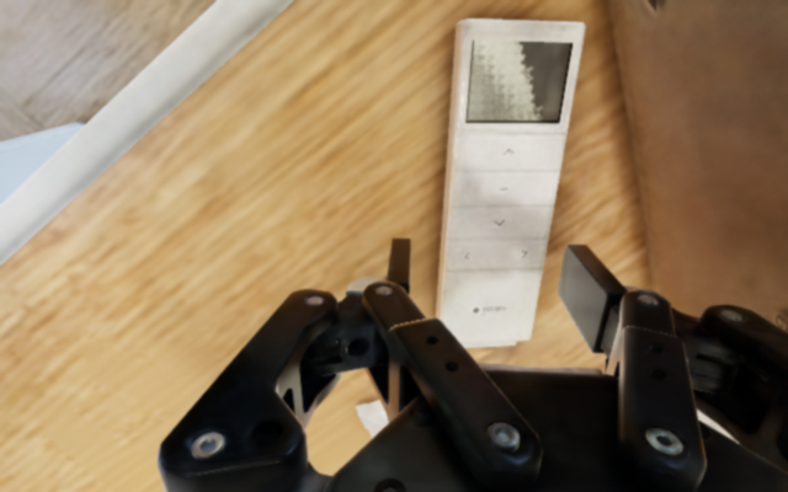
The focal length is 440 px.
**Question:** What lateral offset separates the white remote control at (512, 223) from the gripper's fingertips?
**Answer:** 12 millimeters to the right

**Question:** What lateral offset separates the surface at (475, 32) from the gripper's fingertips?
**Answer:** 8 millimeters to the left

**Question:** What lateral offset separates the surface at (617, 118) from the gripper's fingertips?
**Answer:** 54 millimeters to the right

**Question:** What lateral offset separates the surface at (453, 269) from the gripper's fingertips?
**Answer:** 11 millimeters to the left

